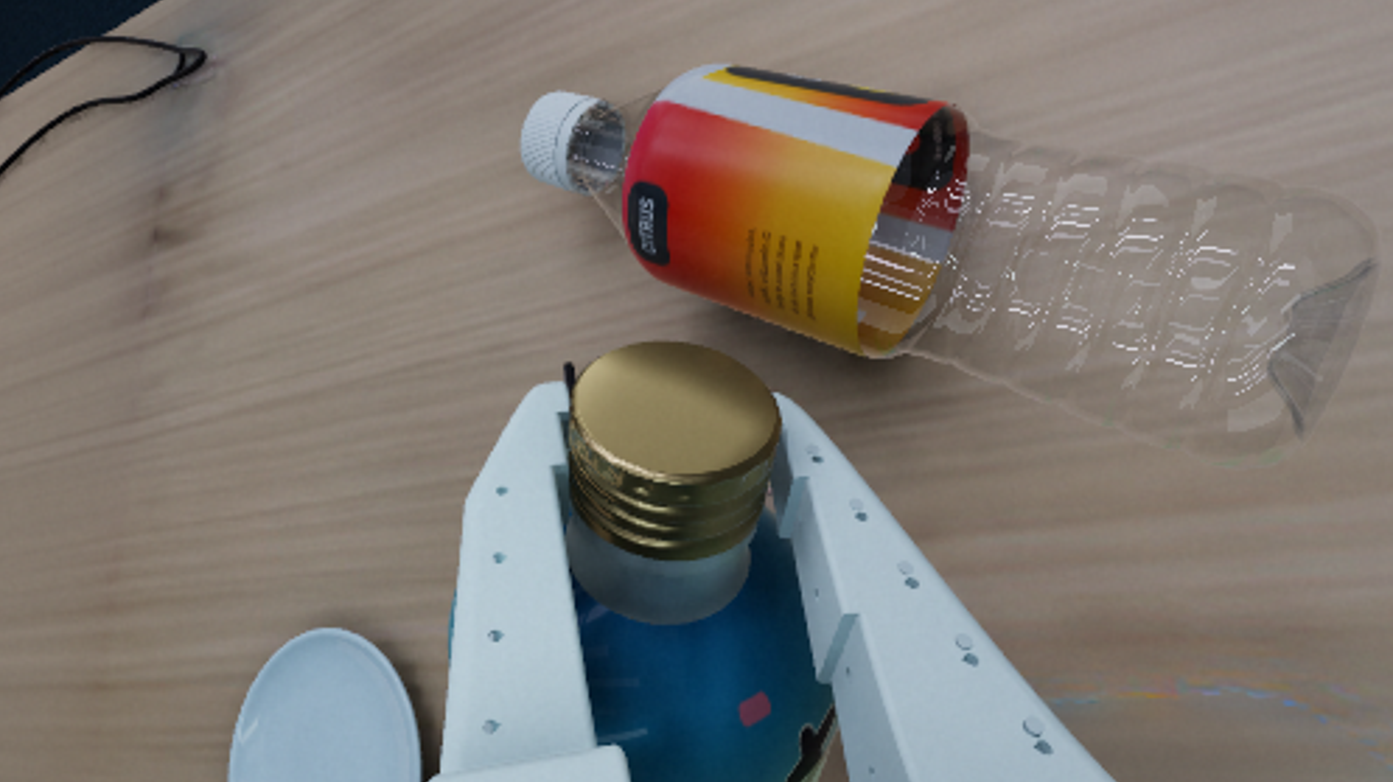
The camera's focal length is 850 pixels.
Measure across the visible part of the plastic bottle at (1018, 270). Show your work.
True size ≈ 18.5 cm
Edges: (566, 167), (1356, 347)
Size in the image = √((1356 - 566)² + (347 - 167)²) = 810 px
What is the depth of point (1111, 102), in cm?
23.6
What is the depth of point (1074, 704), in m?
0.202
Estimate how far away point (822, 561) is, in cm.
10.4
